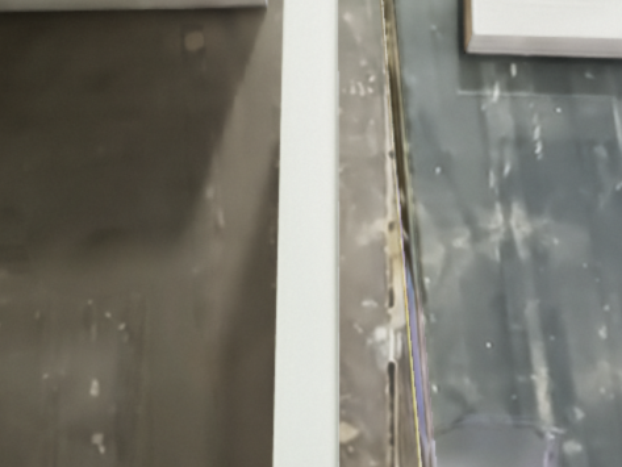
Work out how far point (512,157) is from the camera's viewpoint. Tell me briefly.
33 centimeters from the camera.
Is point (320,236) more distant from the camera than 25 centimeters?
No
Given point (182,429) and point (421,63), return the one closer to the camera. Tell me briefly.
Point (182,429), I think.
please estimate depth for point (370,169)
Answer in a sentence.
Its depth is about 33 centimeters.
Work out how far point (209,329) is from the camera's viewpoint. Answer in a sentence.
That's 31 centimeters.
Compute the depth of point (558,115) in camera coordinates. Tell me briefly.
Close to 34 centimeters.
